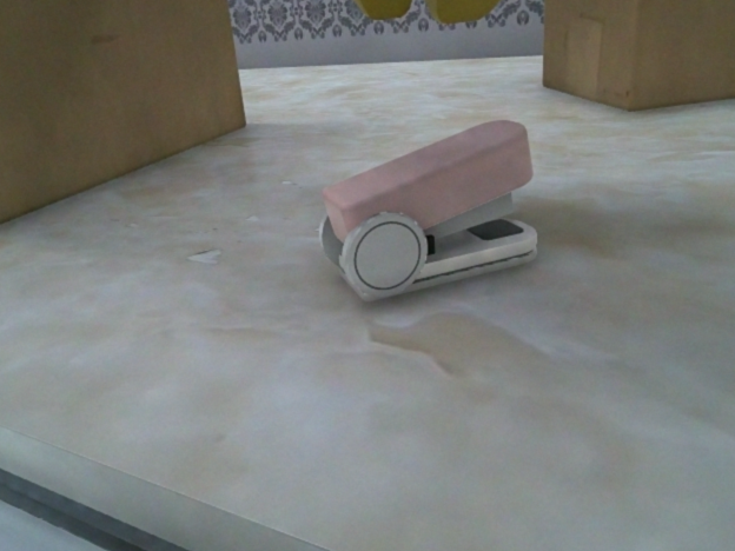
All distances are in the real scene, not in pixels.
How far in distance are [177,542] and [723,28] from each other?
415 mm

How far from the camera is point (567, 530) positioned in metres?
0.11

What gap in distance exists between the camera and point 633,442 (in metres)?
0.13

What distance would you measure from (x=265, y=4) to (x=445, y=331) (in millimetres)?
803

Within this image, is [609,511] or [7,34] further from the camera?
[7,34]

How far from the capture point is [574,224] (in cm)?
23.7

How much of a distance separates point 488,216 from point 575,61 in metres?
0.31

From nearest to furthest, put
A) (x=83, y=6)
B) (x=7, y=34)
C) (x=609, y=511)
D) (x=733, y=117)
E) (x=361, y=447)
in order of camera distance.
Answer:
(x=609, y=511)
(x=361, y=447)
(x=7, y=34)
(x=83, y=6)
(x=733, y=117)

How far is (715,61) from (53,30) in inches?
14.89

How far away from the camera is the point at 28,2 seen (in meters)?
0.30

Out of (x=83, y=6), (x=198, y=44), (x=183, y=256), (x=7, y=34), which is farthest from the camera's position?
(x=198, y=44)

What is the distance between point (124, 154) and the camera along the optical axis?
0.37 metres

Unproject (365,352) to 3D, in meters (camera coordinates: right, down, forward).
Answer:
(-0.001, 0.020, 0.166)

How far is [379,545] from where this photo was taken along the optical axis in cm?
10.8

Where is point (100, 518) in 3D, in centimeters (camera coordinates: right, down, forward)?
(-6.5, 5.9, 15.4)

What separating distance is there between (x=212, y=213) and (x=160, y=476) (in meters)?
0.18

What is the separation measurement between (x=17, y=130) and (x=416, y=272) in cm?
22.6

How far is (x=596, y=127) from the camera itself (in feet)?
1.23

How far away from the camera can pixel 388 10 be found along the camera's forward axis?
0.22 metres

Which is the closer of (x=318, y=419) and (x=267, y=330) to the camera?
(x=318, y=419)

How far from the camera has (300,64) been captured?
34.32 inches

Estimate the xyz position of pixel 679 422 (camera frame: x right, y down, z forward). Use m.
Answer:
(0.062, 0.029, 0.131)
